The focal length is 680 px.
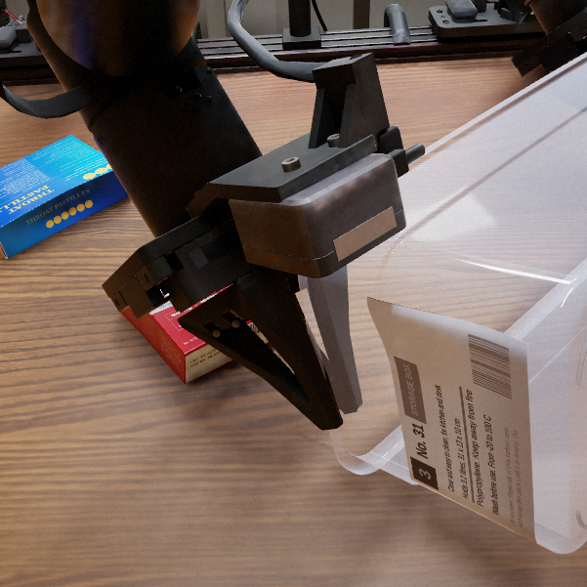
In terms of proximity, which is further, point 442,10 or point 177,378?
point 442,10

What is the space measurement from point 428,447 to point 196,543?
0.411 feet

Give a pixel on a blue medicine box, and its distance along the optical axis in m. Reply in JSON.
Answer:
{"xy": [62, 176], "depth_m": 0.524}

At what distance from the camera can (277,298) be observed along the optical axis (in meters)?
0.256

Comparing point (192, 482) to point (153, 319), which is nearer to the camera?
point (192, 482)

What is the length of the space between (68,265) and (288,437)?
225 millimetres

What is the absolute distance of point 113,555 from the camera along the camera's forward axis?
0.315m

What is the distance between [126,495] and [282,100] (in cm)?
45.9

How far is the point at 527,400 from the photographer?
214 millimetres

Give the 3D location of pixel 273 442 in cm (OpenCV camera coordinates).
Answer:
(-1.0, 7.9, 36.1)

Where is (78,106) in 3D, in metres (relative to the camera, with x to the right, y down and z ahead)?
(-0.077, -0.067, 0.239)

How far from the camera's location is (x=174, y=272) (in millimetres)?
244

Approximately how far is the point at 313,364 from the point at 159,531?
123 mm

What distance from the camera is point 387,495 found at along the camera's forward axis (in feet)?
1.097

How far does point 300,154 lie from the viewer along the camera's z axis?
218mm

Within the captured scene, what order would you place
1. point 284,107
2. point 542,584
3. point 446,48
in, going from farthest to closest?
point 446,48, point 284,107, point 542,584

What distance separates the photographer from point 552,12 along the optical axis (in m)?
0.434

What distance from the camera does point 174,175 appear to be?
256mm
